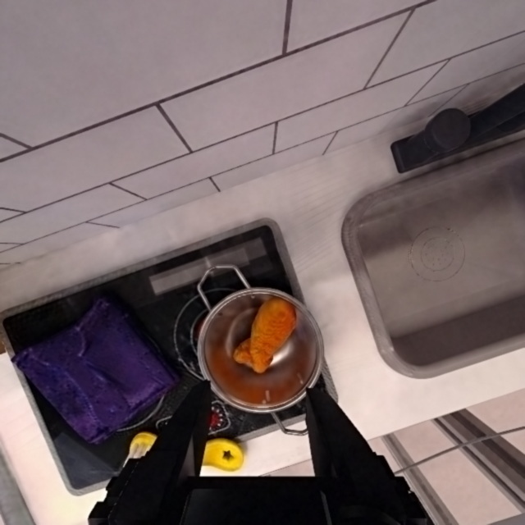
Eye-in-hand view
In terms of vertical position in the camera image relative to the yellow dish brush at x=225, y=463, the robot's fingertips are further up.
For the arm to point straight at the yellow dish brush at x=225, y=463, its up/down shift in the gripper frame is 0.126 metres down.
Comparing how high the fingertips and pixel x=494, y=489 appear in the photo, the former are higher.
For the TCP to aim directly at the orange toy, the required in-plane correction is 0.010 metres right and 0.016 metres up.
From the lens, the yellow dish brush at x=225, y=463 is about 0.188 metres away.
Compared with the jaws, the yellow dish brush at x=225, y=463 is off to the left.
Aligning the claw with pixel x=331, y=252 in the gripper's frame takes 0.065 metres right and 0.068 metres up.
